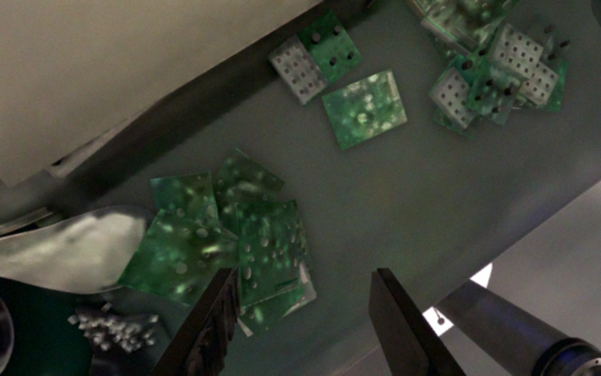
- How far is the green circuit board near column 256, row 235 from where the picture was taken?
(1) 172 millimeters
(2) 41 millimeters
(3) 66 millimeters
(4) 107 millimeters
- (1)
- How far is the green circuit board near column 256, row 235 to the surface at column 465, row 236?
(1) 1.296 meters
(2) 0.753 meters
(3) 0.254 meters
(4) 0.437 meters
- (3)
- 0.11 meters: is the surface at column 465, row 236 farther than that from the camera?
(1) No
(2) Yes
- (2)
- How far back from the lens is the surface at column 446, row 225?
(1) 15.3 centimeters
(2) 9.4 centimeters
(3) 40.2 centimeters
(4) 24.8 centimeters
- (4)
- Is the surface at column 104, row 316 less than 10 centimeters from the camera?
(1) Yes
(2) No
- (2)
